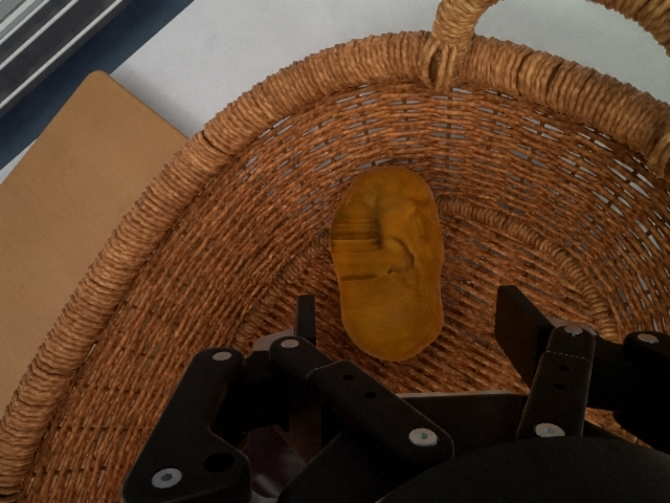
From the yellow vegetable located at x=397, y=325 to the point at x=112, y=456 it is 157 mm.
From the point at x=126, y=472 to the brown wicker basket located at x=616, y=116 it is 274 mm.
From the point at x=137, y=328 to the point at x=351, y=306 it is 105 mm.
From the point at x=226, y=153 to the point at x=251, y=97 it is 27 mm.
